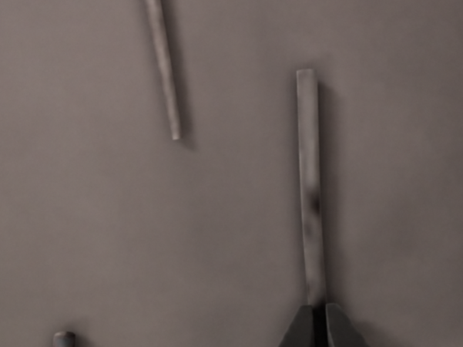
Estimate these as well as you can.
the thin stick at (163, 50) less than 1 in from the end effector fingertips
No

